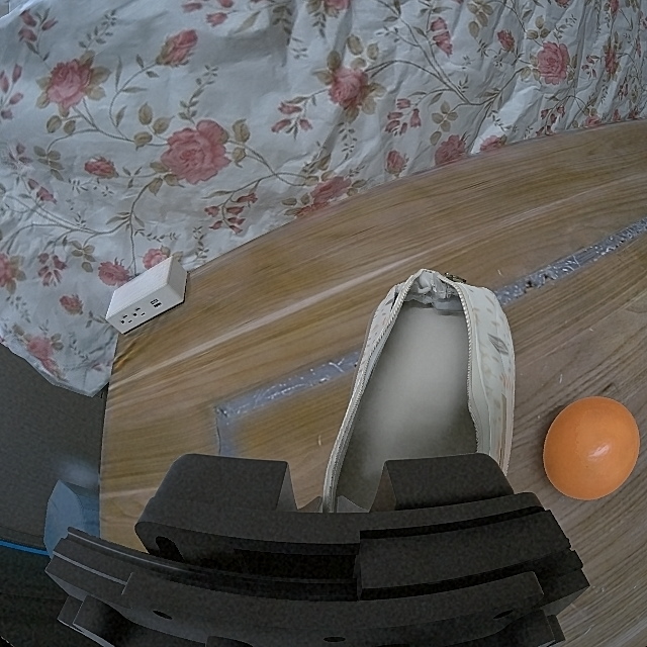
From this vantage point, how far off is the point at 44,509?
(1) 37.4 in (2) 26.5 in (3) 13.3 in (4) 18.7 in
(1)
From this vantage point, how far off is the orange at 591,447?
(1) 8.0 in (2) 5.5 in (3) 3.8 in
(2)
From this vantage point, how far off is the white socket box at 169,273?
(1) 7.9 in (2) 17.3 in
(2)
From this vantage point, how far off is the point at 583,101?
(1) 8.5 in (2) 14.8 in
(2)
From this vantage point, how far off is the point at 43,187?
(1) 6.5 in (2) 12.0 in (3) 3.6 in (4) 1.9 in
(2)
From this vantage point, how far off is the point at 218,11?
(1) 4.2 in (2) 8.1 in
(2)
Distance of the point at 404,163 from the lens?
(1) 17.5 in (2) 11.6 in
(1)
